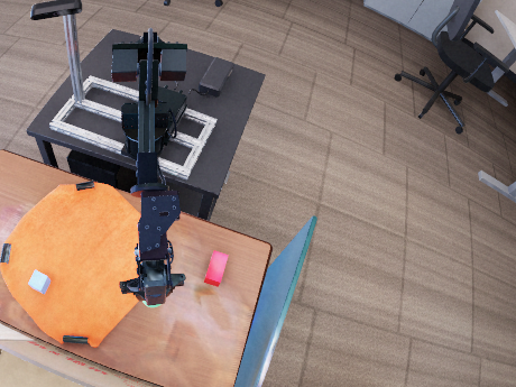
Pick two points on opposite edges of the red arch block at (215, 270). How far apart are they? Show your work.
Real span ≈ 6.4 cm
Edge pixels: (211, 284), (221, 252)
Apparent span = √((221 − 211)² + (284 − 252)²) = 34 px
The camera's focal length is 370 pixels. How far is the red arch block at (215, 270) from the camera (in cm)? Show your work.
Depth = focal length × real span / apparent span = 370 × 6.4 / 34 = 69.6 cm
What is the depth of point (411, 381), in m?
1.464
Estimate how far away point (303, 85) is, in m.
2.030
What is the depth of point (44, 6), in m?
0.445
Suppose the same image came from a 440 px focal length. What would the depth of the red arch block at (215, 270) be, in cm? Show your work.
Depth = focal length × real span / apparent span = 440 × 6.4 / 34 = 82.8 cm
